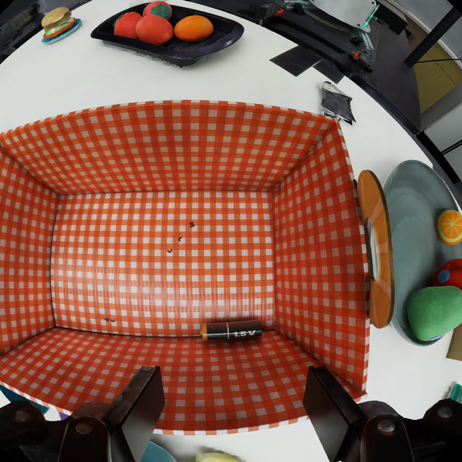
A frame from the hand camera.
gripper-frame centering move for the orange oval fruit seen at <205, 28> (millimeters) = left: 39 and up: 368
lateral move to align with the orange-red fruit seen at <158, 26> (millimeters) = left: 102
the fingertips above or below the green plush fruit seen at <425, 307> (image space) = below
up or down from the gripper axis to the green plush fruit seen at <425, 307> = down
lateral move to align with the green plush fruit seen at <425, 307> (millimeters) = right: 223
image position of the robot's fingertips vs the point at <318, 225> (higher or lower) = lower
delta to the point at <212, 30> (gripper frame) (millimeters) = left: 30, up: 377 and forward: 131
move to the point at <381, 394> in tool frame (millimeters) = right: 200, down: 148 and forward: 118
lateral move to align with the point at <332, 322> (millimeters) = right: 63
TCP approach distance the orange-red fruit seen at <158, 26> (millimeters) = 97
